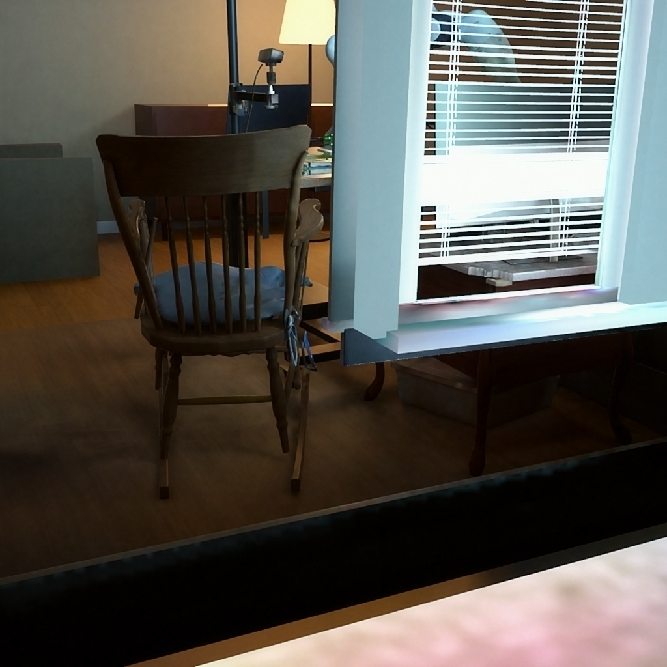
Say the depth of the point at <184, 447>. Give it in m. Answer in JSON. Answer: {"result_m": 2.48}
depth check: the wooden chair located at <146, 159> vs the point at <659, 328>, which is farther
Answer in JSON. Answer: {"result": "point at <659, 328>"}
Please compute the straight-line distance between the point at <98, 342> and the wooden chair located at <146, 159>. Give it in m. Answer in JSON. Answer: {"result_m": 1.57}
